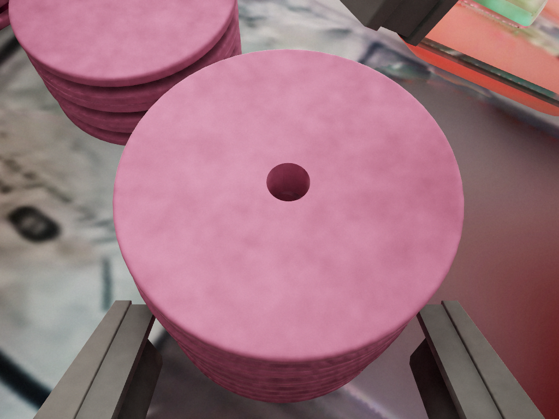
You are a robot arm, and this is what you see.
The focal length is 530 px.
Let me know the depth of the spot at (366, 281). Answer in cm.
12.1 cm
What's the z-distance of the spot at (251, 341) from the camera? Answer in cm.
11.6 cm
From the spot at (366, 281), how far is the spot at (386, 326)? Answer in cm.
1.1 cm
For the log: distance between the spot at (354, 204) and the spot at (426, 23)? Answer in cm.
4.4 cm
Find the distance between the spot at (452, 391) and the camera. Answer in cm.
12.0 cm
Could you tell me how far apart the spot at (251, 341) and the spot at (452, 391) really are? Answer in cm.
4.7 cm
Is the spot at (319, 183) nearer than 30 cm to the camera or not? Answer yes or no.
yes
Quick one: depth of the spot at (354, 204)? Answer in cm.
13.0 cm
